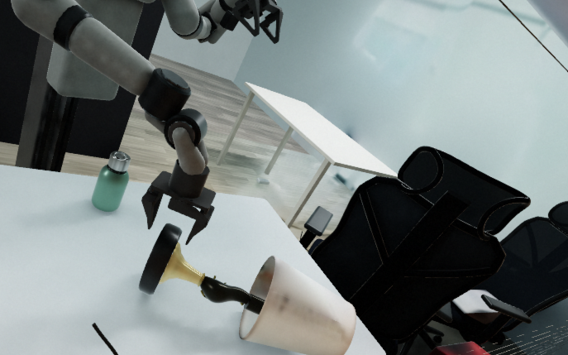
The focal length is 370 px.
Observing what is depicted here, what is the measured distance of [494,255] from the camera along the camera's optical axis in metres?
1.210

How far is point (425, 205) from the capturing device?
1202 mm

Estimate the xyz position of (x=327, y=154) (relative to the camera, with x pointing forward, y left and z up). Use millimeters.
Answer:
(2270, -247, 134)

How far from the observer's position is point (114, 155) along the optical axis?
74.5cm

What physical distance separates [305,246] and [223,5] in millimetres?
1033

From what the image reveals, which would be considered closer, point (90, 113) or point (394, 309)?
point (394, 309)

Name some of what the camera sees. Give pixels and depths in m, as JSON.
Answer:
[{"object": "chair", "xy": [441, 229], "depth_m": 1.194}, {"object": "table lamp", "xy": [273, 302], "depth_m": 0.619}]

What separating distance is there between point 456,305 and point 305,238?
1039 mm

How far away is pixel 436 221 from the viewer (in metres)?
1.191

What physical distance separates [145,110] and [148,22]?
1.844m

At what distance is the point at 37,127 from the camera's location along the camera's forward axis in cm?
99.0

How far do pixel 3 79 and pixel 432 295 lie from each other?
7.482 feet

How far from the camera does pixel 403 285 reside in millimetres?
1366

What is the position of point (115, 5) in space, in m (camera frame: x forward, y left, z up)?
(0.841, 0.401, 0.407)

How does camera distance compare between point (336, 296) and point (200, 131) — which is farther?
point (336, 296)

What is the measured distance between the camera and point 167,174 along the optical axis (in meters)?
0.620

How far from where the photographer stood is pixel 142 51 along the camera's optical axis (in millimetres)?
2150

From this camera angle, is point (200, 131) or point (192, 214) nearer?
point (200, 131)
